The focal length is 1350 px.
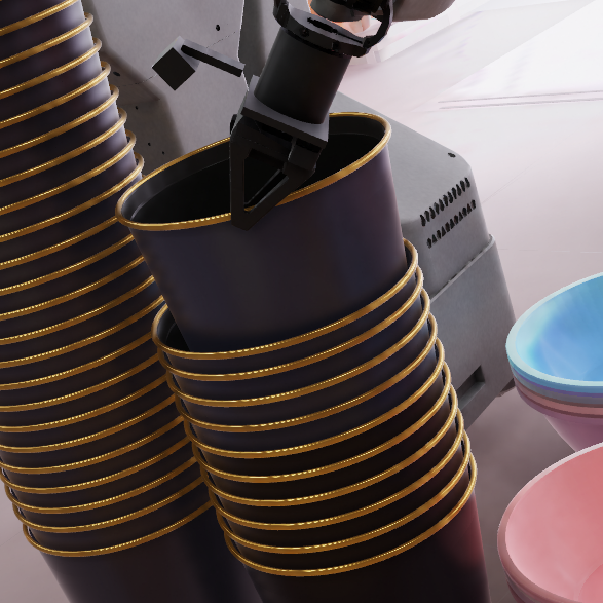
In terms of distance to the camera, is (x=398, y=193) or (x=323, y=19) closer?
(x=323, y=19)

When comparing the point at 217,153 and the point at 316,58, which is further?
the point at 217,153

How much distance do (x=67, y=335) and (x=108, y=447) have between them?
0.120 meters

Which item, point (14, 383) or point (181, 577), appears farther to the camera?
point (181, 577)

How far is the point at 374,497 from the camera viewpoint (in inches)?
45.06

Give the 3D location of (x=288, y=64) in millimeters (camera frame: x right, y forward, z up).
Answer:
(-10, 972, 171)

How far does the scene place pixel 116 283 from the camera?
1.248 meters

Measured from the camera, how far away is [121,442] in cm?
128.1

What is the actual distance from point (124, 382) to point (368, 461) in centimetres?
26.8

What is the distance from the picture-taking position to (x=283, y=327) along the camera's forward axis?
1092 mm

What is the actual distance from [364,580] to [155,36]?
679 mm

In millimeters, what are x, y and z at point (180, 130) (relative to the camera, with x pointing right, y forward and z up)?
(-139, 1546, 196)

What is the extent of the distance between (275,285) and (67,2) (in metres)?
0.338

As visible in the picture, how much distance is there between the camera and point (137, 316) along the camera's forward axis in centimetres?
126.0

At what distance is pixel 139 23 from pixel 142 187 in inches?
14.00

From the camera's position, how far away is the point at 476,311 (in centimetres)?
175.8

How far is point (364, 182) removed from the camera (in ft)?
3.552

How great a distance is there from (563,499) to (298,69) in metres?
0.644

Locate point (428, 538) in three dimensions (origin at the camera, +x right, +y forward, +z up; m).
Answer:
(0.111, 1.176, -0.207)

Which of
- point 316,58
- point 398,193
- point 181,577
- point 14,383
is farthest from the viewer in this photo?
point 398,193

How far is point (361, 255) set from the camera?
1.094 metres

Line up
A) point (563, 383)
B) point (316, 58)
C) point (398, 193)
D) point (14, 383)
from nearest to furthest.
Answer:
point (316, 58)
point (14, 383)
point (563, 383)
point (398, 193)

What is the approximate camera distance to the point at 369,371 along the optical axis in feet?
3.651
